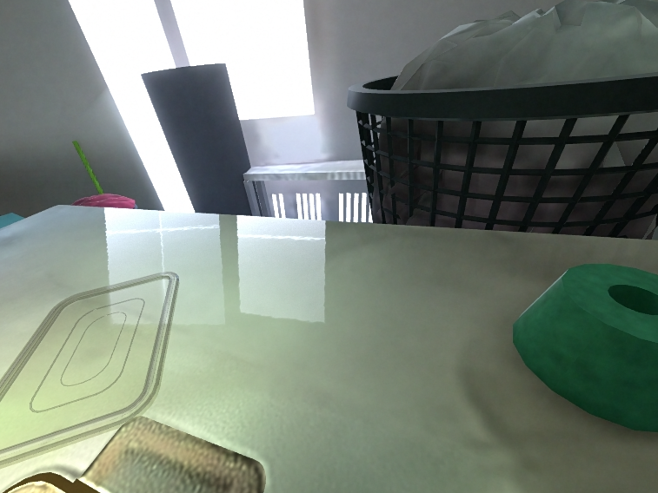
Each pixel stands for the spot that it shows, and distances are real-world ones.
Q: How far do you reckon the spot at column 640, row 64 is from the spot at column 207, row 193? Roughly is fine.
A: Straight line: 111 cm.
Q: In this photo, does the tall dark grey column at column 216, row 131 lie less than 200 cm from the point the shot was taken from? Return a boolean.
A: true
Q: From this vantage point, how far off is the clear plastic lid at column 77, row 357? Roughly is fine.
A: It's about 16 cm away.
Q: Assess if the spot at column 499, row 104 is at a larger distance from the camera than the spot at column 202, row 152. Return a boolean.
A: false
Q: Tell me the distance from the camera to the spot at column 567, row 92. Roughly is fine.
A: Depth: 20 cm.
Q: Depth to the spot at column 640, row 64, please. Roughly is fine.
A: It's 25 cm away.
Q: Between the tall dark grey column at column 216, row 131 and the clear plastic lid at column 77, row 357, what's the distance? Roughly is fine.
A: Approximately 97 cm.
